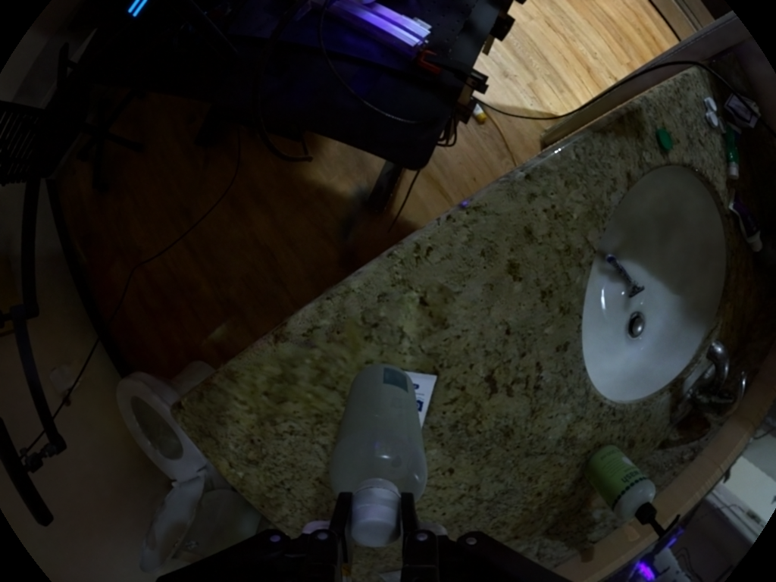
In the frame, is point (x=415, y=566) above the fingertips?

no

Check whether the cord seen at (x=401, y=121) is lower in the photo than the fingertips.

no

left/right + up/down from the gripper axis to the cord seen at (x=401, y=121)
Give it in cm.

right: 2.4, up: 36.5

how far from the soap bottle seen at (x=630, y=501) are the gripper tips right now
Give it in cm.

36.4

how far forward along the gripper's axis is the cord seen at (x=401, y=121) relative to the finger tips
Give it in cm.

19.4

